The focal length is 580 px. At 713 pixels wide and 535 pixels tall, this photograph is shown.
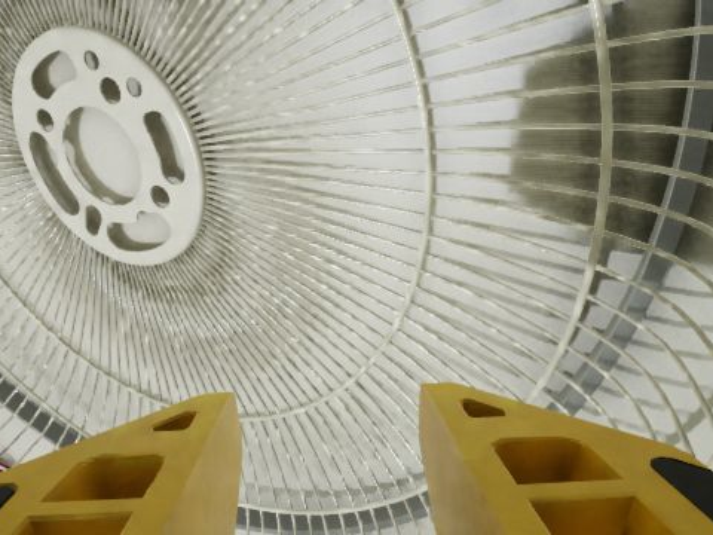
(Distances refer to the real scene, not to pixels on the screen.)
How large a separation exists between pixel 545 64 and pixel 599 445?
11.6cm

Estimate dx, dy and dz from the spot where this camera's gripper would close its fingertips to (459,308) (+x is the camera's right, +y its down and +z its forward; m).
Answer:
(0.040, -0.010, 0.103)

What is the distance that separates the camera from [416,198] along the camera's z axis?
0.190 m

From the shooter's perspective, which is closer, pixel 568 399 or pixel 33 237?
pixel 568 399

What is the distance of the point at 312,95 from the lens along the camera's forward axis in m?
0.188

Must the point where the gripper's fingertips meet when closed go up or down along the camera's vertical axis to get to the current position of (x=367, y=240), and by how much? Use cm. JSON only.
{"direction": "up", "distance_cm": 3.3}

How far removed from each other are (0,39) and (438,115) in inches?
7.34

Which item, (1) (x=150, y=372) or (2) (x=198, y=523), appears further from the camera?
(1) (x=150, y=372)

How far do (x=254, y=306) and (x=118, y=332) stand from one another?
95 mm

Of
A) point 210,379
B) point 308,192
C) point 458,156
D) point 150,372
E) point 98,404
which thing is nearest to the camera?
point 458,156

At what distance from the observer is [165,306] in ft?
0.877

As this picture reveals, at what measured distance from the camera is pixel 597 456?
0.069 meters

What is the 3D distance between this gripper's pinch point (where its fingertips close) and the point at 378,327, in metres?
0.126

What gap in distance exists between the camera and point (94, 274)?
0.271m

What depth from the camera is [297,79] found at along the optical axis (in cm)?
18.4

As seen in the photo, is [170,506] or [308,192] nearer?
[170,506]

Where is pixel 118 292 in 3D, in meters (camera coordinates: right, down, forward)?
(-0.113, 0.012, 0.270)

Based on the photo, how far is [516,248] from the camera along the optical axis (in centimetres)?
18.4

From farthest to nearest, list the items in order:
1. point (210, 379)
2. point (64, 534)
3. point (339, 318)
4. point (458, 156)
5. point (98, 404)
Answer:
point (98, 404), point (210, 379), point (339, 318), point (458, 156), point (64, 534)

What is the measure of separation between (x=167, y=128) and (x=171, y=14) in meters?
0.043

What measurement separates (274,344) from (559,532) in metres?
0.190

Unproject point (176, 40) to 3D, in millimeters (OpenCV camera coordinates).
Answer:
(-61, -76, 193)

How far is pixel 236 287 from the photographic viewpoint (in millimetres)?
242

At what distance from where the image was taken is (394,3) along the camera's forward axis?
161 millimetres

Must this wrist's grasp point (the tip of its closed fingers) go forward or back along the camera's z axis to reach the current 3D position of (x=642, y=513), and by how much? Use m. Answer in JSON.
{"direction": "back", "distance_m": 0.036}

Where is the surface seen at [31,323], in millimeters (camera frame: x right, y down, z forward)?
(-186, 32, 323)
